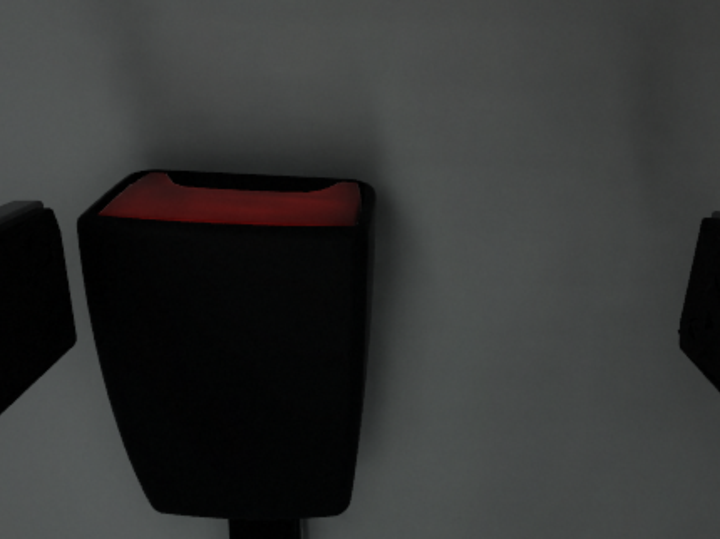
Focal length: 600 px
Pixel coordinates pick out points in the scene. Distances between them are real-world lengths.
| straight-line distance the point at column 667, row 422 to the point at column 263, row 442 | 0.102 m |
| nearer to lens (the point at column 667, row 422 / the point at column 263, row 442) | the point at column 263, row 442 |
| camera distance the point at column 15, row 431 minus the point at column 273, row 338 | 0.051 m |
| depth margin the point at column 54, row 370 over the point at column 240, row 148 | 0.022 m |
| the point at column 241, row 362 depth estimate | 0.109 m |
